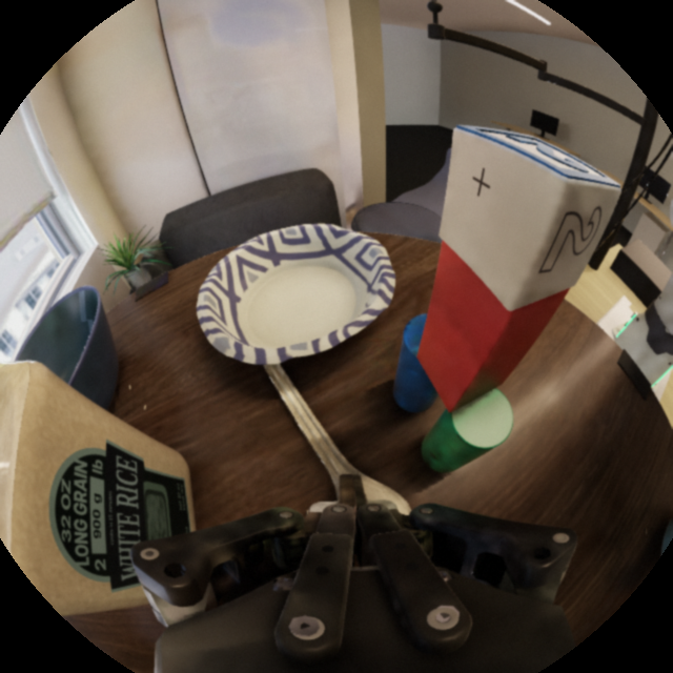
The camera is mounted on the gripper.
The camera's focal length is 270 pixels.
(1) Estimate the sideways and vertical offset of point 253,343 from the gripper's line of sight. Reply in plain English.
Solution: The move is 2.6 inches left and 3.2 inches up.
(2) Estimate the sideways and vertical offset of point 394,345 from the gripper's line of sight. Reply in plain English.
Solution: The move is 1.4 inches right and 3.2 inches up.
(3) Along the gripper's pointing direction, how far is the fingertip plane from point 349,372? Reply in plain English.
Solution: Still 1.9 inches.
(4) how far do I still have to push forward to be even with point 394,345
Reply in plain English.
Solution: About 2.2 inches along the axis.
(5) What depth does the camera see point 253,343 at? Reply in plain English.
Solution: The depth is 7.5 inches.
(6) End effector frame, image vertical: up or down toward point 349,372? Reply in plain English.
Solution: Looks like up.
